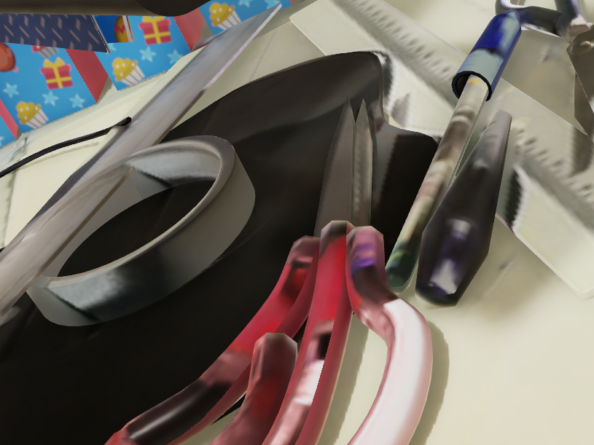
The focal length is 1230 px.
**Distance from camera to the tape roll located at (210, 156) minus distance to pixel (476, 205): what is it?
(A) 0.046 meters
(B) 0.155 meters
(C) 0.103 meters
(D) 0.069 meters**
C

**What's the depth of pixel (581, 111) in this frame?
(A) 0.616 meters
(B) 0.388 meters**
B

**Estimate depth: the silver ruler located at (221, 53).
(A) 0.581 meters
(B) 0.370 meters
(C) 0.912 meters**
A

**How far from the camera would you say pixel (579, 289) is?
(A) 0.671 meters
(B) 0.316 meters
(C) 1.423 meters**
B

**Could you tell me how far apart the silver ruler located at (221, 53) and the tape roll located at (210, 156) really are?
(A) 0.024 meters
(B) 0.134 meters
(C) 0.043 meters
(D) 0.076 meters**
B

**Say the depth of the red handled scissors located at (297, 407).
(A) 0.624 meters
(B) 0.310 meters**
B

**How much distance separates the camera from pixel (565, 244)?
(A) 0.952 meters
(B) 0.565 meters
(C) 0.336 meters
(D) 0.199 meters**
C

